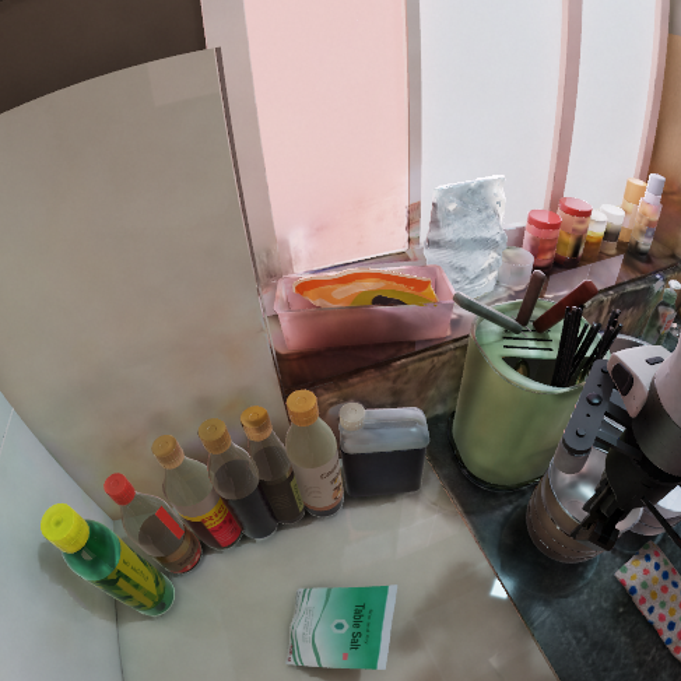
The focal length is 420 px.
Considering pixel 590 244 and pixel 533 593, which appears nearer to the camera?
pixel 533 593

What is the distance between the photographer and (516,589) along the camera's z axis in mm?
475

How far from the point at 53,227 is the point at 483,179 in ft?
1.91

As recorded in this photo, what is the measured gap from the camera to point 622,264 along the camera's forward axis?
0.75 metres

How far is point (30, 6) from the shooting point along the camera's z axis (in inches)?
7.50

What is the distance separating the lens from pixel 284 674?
417mm

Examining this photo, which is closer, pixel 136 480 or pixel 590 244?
pixel 136 480

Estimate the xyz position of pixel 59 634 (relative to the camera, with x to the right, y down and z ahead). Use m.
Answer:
(-0.324, 0.343, 0.321)

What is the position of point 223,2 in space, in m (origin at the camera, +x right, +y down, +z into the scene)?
(-0.145, -0.408, 0.375)

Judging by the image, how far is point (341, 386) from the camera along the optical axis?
0.57 meters

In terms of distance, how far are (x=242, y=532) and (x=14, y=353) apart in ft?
1.34

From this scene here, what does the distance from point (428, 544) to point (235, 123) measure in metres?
0.64

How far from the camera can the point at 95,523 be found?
0.39m

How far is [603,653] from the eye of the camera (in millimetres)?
372

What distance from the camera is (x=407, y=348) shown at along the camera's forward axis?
0.60 metres

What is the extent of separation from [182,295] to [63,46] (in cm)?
26.9

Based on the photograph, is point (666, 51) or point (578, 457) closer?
point (578, 457)
